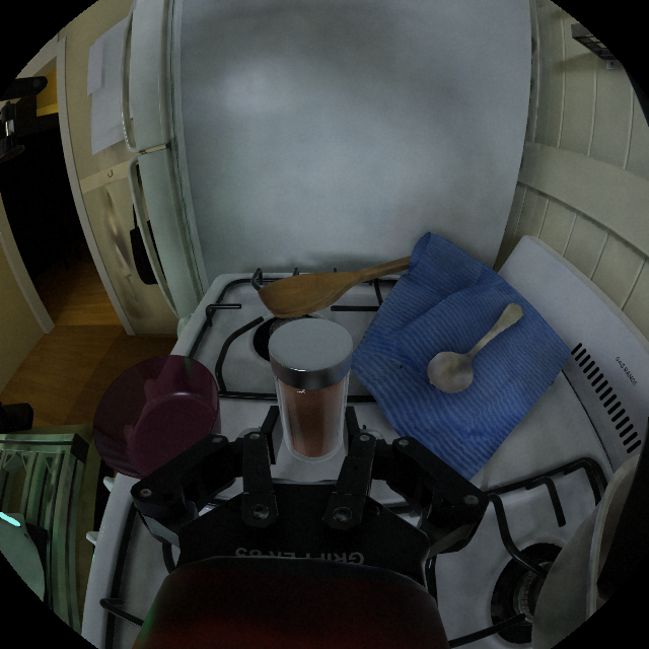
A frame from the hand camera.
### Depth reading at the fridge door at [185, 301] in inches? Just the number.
22.7

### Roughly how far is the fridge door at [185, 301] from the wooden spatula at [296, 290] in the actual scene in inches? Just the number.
15.1

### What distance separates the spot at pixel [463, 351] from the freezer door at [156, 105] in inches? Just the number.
23.8

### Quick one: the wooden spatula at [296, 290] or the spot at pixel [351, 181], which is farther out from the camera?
spot at pixel [351, 181]

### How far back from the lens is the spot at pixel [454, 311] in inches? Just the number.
10.9

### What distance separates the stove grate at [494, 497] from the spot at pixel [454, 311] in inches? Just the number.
7.7

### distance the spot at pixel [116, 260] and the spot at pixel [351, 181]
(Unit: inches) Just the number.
64.4

